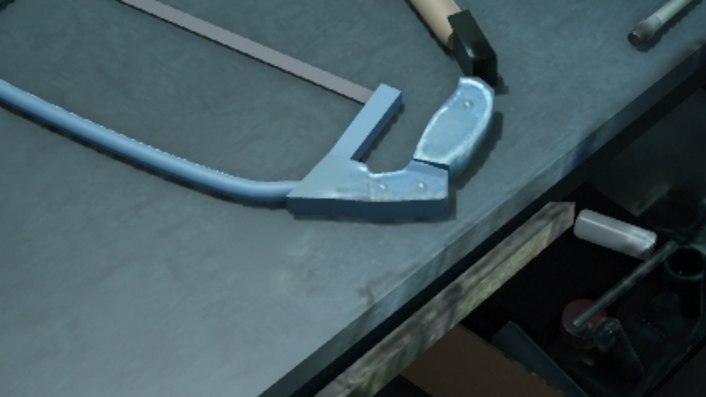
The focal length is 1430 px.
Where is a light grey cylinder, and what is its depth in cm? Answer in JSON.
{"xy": [642, 247], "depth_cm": 143.3}
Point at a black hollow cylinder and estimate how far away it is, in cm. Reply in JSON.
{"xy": [686, 283], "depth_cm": 141.6}
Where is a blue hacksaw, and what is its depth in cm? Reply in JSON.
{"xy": [376, 196], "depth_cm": 82.3}
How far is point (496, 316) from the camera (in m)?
1.444
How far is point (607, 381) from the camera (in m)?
1.408
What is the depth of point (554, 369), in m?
1.388
